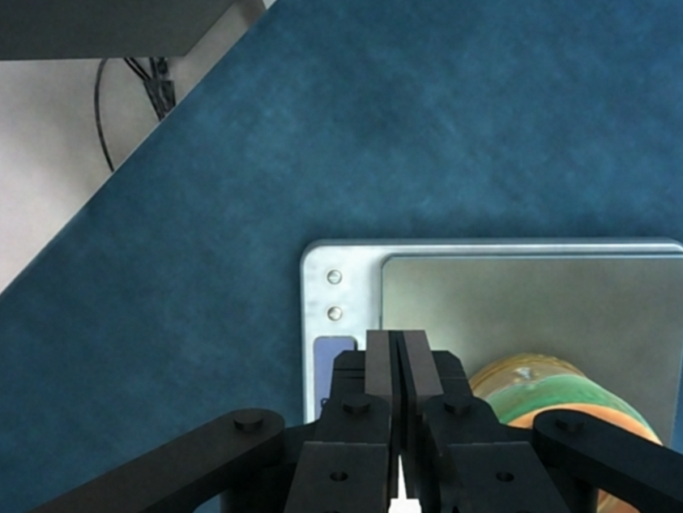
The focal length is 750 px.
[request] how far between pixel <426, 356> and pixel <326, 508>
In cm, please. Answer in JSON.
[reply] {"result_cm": 6.5}
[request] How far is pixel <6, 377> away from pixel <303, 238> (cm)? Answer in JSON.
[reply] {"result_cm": 11.2}
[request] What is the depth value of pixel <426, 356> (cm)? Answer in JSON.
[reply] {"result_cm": 15.4}
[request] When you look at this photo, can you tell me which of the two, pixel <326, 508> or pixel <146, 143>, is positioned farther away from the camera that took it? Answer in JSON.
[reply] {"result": "pixel <146, 143>"}
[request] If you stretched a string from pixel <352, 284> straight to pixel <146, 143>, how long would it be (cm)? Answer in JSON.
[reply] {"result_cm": 7.8}
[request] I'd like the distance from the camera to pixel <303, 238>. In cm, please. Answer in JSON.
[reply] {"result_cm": 24.3}
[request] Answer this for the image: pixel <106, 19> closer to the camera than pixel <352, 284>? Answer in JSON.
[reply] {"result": false}
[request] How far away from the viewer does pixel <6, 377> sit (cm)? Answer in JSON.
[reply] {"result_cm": 25.5}
